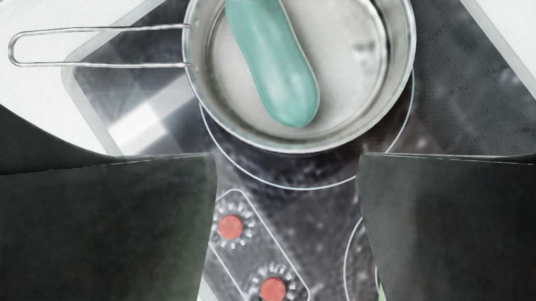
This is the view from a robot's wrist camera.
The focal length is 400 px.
Operator: Figure out the distance from the fingertips to the green toy vegetable @ (298, 94).
Robot: Approximately 6.5 centimeters
Operator: What is the projected distance from the fingertips to the spot at (141, 129) along the approach direction?
Robot: Approximately 7.8 centimeters
Operator: is the spot at (141, 129) left of the jaws
Robot: Yep
Operator: Before grasping the spot at (342, 213), should you move the gripper right?
Robot: Yep
Operator: How big is the sideways gap from the hand to the spot at (288, 186), and which way?
Robot: 0.5 centimeters to the right
